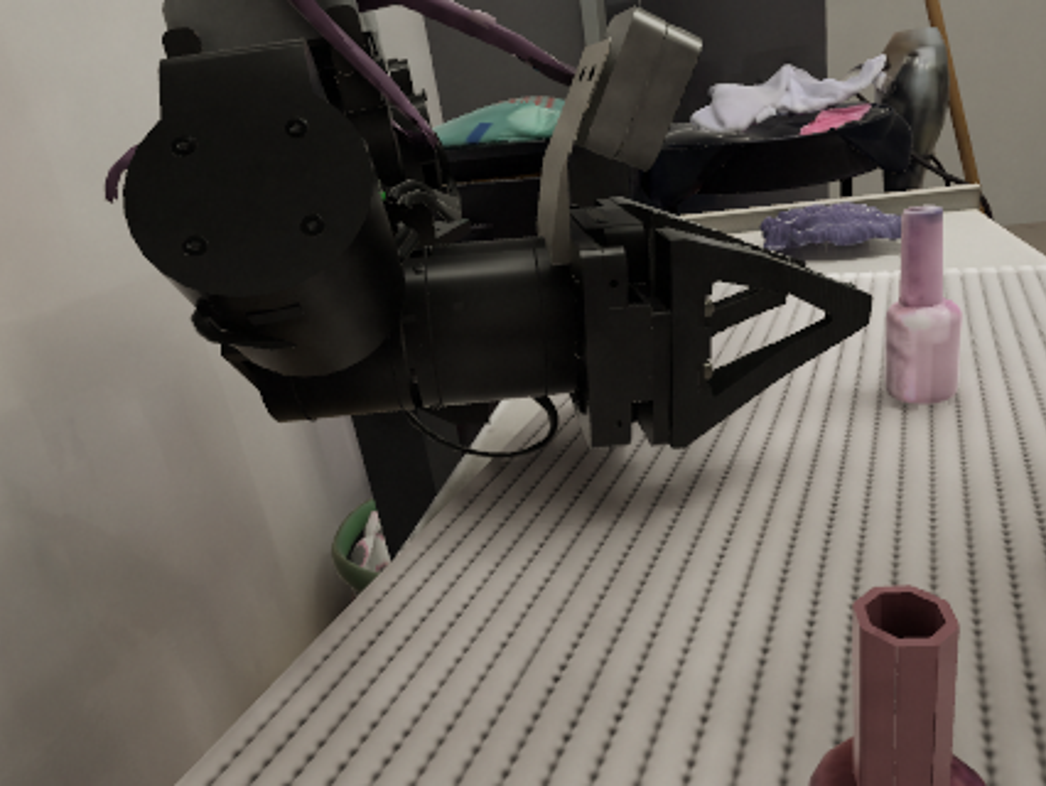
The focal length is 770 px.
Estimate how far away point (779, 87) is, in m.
1.27
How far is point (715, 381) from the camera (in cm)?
25.9
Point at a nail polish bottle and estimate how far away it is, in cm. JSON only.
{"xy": [922, 337], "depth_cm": 28.9}
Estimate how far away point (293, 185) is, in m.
0.18
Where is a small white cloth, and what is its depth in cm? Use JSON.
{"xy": [728, 114], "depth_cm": 120.7}
